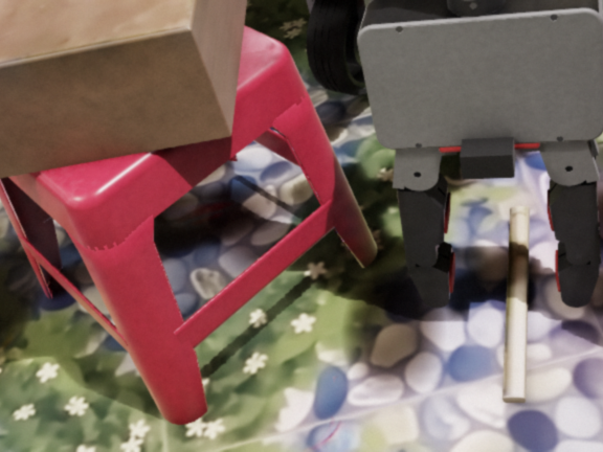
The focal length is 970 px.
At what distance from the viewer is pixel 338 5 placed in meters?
1.048

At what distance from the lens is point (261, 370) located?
0.917 m

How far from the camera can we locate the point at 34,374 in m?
0.982

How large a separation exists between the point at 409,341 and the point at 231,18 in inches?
13.21

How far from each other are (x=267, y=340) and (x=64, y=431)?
209mm

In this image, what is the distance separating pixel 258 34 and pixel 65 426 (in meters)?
0.411

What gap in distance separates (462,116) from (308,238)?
0.734 ft

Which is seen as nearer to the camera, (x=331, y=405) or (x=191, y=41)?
(x=191, y=41)

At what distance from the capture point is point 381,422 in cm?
84.6

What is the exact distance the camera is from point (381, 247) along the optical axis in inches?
38.98

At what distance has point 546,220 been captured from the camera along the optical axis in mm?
963

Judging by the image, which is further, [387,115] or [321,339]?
[321,339]

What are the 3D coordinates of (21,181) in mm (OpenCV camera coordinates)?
(-236, -38, 825)

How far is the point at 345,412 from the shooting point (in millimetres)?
862

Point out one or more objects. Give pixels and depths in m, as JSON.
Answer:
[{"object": "thin tan stick", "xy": [513, 312], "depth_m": 0.882}, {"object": "red plastic stool", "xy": [114, 250], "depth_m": 0.767}]

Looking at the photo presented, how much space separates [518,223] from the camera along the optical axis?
95.6cm

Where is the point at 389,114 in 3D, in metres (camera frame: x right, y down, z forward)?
(0.069, -0.087, 0.751)

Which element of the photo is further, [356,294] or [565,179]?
[356,294]
